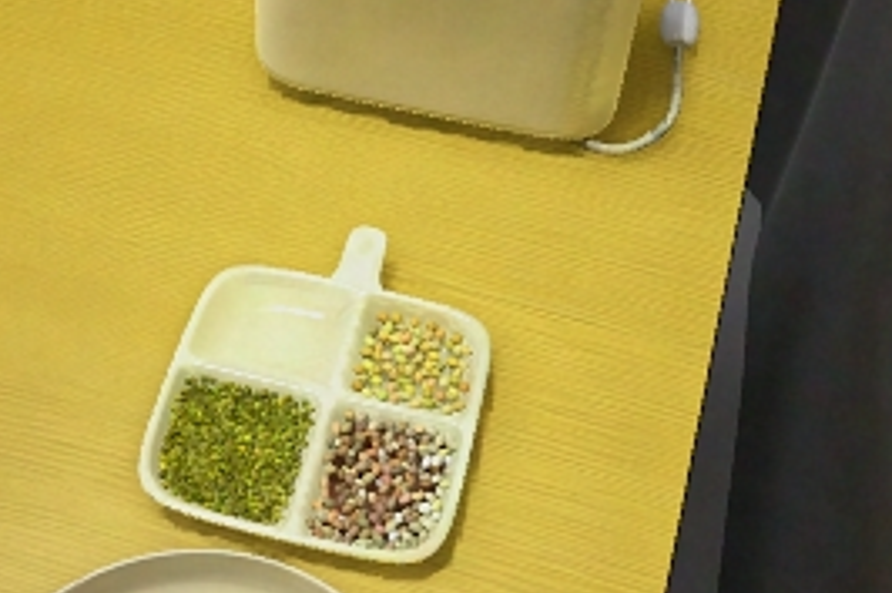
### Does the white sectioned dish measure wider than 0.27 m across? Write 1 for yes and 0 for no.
0

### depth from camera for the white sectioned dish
~0.783 m

